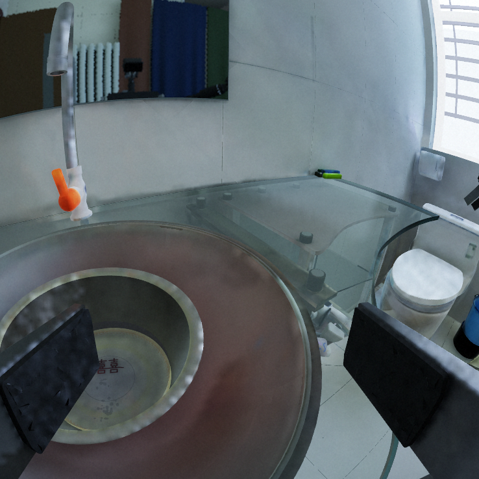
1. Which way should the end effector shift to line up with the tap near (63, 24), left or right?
left
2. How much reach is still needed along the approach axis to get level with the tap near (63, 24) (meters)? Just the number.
0.100
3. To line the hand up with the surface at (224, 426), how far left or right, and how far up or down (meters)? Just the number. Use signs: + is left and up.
(-0.005, -0.132)
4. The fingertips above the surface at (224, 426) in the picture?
yes
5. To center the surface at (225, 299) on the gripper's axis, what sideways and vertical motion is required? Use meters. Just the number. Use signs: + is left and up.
(-0.009, -0.069)
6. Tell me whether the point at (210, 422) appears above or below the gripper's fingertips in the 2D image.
below
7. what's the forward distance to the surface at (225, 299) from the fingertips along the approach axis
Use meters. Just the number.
0.216
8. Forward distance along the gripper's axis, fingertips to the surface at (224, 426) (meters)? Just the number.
0.077
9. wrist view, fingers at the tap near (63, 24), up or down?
up
